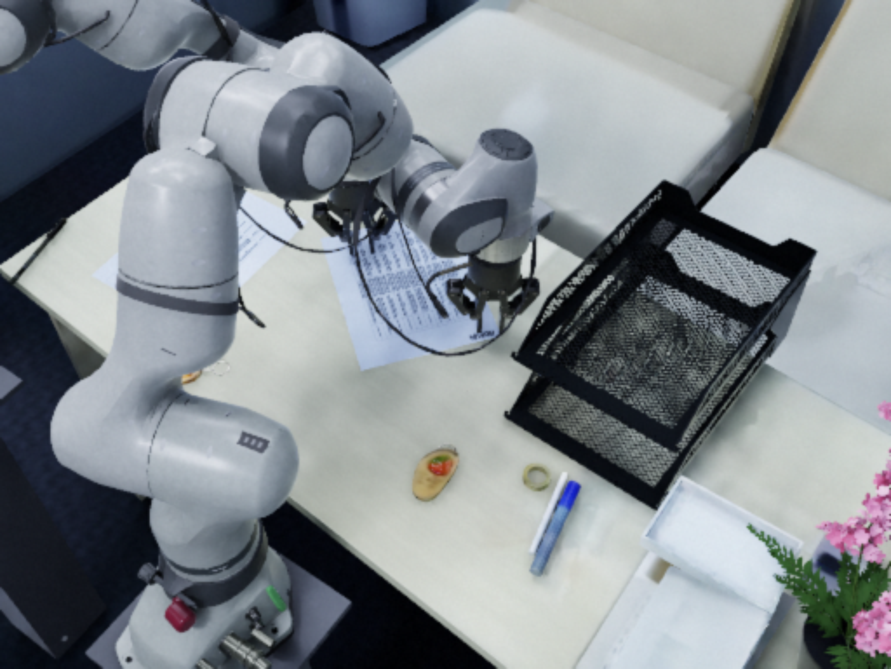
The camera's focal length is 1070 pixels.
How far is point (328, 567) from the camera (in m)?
2.193
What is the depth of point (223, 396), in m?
1.552
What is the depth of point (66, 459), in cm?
106.3
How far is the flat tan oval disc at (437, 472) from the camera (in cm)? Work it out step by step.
True size ≈ 5.0 cm
Endpoints: (419, 461), (448, 480)
Size in pixels = sqrt((448 - 419)^2 + (480 - 461)^2) = 35 px
Depth = focal length * true size / size in pixels = 1070 * 5.0 / 35 = 152.9 cm
